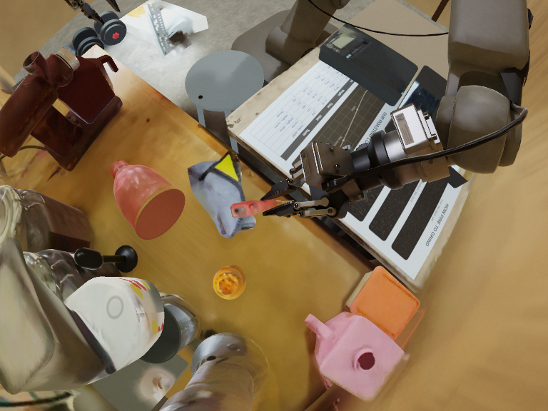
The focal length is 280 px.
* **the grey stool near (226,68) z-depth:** 95.0cm
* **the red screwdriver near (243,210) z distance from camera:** 37.9cm
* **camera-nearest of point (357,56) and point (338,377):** point (338,377)
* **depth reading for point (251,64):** 95.8cm
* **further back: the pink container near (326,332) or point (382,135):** the pink container near (326,332)
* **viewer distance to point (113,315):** 24.3cm
